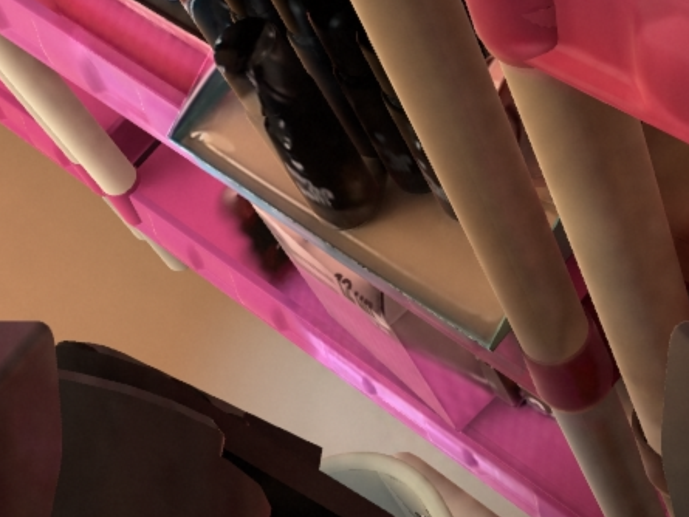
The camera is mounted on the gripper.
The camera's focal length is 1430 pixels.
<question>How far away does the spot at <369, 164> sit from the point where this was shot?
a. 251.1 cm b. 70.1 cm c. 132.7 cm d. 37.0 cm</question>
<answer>b</answer>
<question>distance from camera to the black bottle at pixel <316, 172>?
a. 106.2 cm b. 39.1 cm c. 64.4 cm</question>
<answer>c</answer>
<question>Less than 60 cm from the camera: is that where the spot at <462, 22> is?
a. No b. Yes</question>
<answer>b</answer>
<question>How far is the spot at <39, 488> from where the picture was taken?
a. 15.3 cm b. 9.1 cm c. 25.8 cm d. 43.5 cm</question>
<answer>b</answer>
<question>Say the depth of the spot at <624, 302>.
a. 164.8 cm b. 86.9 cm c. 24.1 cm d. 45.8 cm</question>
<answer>d</answer>
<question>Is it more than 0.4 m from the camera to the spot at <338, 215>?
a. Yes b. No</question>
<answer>a</answer>
